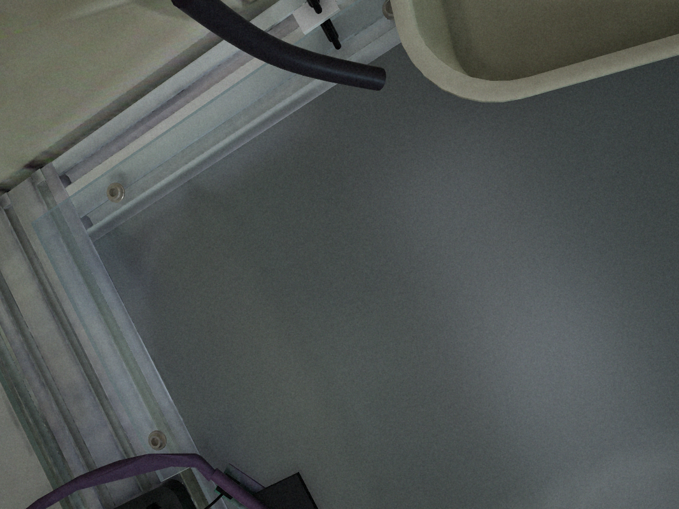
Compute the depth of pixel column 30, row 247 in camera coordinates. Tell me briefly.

Pixel column 30, row 247 sits 0.389 meters from the camera.

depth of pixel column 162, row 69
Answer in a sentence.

From where the picture was taken, pixel column 162, row 69 is about 0.351 meters away.

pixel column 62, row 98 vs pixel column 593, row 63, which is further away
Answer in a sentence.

Between pixel column 593, row 63 and pixel column 62, row 98, the one that lies farther from the camera is pixel column 62, row 98.

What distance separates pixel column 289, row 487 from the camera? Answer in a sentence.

The camera sees pixel column 289, row 487 at a depth of 0.330 meters.

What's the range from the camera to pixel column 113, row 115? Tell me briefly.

Pixel column 113, row 115 sits 0.373 meters from the camera.

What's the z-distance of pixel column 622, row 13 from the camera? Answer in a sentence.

The distance from the camera to pixel column 622, row 13 is 0.276 meters.

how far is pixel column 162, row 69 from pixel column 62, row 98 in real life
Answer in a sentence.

The segment joining pixel column 62, row 98 and pixel column 162, row 69 has a length of 0.059 meters.

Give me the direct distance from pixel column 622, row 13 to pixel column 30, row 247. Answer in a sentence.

The real-world distance between pixel column 622, row 13 and pixel column 30, row 247 is approximately 0.374 meters.

